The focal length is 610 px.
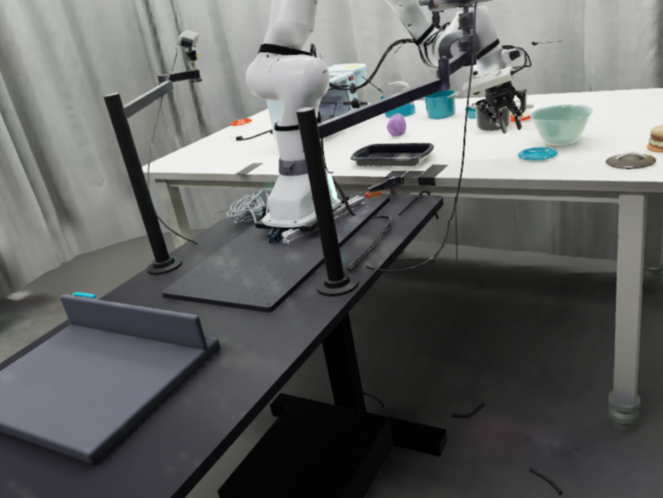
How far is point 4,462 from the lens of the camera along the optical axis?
0.945 metres

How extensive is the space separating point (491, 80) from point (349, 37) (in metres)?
1.442

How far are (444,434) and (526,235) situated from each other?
1312 millimetres

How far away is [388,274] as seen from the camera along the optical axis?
9.431 ft

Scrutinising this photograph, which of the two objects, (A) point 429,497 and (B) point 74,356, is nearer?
(B) point 74,356

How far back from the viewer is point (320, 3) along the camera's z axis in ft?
9.377

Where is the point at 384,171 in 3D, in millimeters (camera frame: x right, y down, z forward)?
(157, -229, 1808)

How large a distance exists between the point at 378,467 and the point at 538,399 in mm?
595

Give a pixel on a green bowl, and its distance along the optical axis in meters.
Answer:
(553, 129), 1.701 meters

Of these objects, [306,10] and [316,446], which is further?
[316,446]

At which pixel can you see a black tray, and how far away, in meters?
(362, 154), 1.945 meters

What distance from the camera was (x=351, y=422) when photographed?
1745 mm

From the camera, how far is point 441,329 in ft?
7.831

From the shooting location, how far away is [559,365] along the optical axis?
2069 millimetres

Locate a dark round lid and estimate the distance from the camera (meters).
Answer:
(633, 160), 1.523 meters

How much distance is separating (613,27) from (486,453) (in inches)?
63.20

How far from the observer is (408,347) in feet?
7.589

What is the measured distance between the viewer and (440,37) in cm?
159.3

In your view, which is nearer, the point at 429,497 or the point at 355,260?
the point at 355,260

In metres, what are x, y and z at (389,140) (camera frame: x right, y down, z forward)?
(0.198, -0.371, 2.100)

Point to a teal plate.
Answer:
[544,152]
